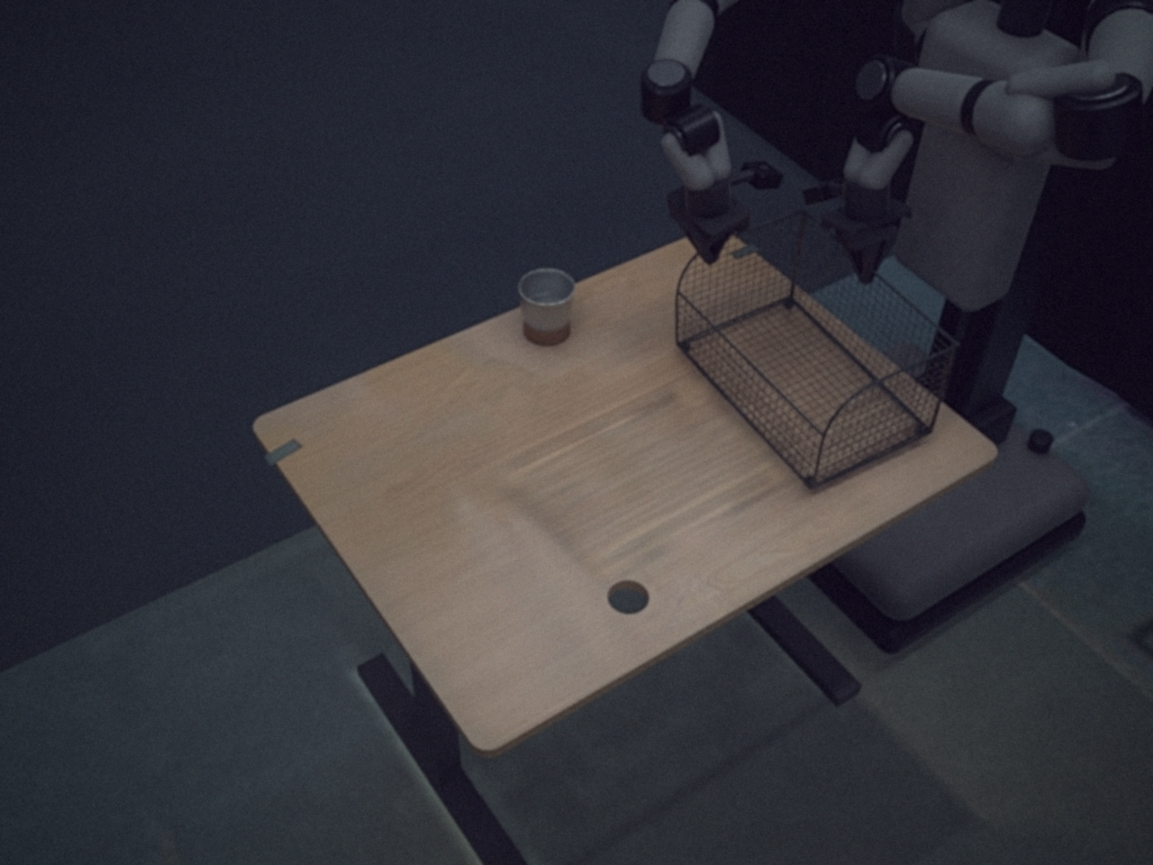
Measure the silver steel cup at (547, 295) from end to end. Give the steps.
Physical size ≈ 11.1 cm
Opposite edges: (547, 268), (547, 346)
Apparent size = 346 - 268 = 78 px
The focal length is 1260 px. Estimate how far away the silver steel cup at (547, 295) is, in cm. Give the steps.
Distance from the camera = focal length * physical size / apparent size = 1260 * 11.1 / 78 = 179.3 cm
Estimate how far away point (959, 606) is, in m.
2.117
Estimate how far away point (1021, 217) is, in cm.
175.4
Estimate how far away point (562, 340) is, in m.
1.795
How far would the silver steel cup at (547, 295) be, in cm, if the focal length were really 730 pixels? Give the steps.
Distance from the camera = focal length * physical size / apparent size = 730 * 11.1 / 78 = 103.9 cm
